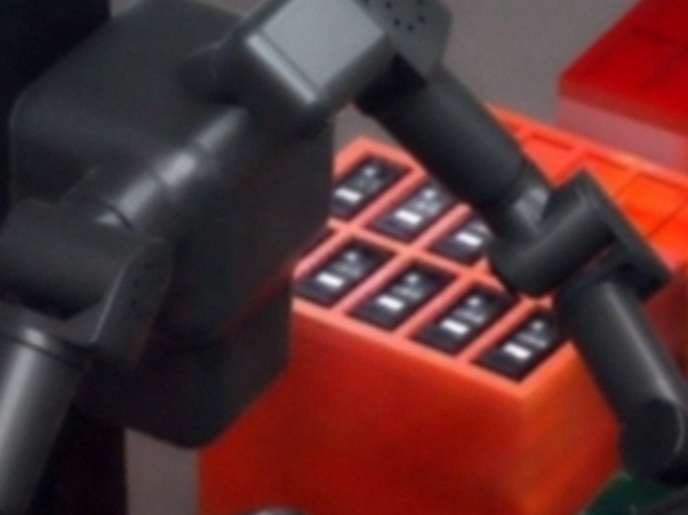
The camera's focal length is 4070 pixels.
Ranking the black handsets at column 352, row 189 and point column 205, row 231 by depth, the farther comes out as the black handsets at column 352, row 189.
In this image, the depth of point column 114, row 379 is roughly 12.1 feet.
The distance from the camera to point column 4, row 60 is 11.8 feet.
From the camera's viewpoint, the closer of point column 277, row 473 and point column 651, row 369 is point column 651, row 369.
Along the camera's viewing axis, point column 300, row 307 is 13.7 feet out.
Point column 205, row 231 and the black handsets at column 352, row 189 are 2.9 feet apart.
